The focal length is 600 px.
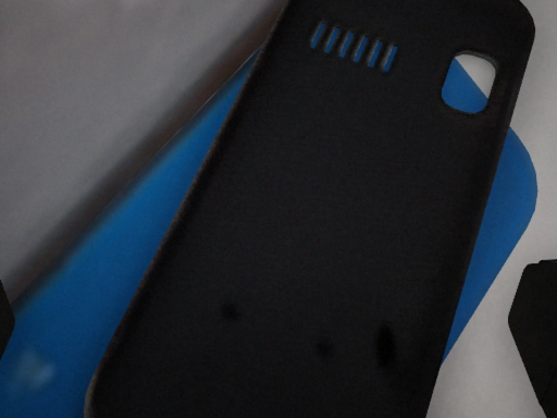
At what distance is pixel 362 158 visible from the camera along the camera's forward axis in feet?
0.398

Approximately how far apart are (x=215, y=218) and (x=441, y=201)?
0.044 m

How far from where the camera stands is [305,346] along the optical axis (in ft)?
0.347

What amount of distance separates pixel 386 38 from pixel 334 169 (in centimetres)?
3.5

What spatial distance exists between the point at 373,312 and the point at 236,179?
0.121 ft

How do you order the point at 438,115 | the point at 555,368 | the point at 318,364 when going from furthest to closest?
the point at 438,115 → the point at 318,364 → the point at 555,368

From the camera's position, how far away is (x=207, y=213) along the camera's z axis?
116 millimetres

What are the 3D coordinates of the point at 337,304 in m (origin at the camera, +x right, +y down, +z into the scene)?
(0.011, 0.017, 0.109)

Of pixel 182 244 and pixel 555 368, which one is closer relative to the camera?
pixel 555 368

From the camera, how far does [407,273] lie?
0.111m

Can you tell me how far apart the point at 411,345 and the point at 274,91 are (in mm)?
59

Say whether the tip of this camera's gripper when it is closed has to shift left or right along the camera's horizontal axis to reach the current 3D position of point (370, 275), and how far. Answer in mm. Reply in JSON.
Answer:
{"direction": "right", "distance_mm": 20}

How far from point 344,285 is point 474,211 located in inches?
1.13

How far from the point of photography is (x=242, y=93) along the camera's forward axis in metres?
0.122

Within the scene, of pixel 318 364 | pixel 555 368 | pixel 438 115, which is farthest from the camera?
pixel 438 115

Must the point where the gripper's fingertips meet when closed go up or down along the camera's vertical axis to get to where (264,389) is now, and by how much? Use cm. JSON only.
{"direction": "down", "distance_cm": 2.5}

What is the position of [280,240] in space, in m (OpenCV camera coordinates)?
(0.000, 0.006, 0.114)

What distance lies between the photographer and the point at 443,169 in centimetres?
12.0

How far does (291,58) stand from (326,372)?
2.65 inches

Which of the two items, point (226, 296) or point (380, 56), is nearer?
point (226, 296)

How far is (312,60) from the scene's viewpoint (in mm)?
132

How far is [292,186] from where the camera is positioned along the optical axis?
0.389 ft

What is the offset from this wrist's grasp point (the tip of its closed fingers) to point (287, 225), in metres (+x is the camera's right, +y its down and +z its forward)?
(0.005, -0.002, 0.033)

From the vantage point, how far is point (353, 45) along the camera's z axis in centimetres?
13.3

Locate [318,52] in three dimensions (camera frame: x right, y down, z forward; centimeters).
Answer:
(0.9, -3.4, 13.2)

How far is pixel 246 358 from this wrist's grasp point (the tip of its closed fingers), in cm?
3.1
